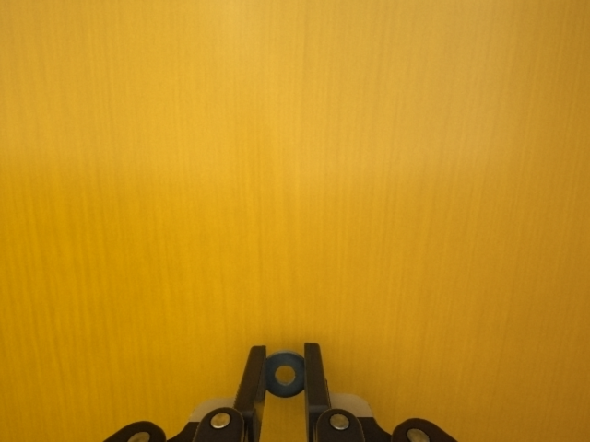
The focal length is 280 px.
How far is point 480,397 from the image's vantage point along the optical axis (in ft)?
0.468

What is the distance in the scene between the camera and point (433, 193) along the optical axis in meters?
0.131

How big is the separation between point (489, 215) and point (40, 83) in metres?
0.215

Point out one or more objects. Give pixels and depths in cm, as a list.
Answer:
- washer (295, 360): 11.7 cm

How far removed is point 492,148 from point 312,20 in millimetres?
99

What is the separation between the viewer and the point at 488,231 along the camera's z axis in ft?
0.436

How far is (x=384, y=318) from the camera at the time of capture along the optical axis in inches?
5.45

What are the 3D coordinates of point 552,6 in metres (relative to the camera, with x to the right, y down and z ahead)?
(0.111, -0.092, 0.121)

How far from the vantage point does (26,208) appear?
0.441 ft

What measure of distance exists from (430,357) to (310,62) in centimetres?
15.2

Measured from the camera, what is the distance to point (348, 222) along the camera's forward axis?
0.133 m

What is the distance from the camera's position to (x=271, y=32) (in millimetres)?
124

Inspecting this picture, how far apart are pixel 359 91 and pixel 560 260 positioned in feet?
0.408

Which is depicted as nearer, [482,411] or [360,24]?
[360,24]

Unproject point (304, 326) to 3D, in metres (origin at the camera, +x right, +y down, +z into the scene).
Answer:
(0.005, 0.052, 0.139)

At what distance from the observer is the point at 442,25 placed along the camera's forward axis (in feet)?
0.403
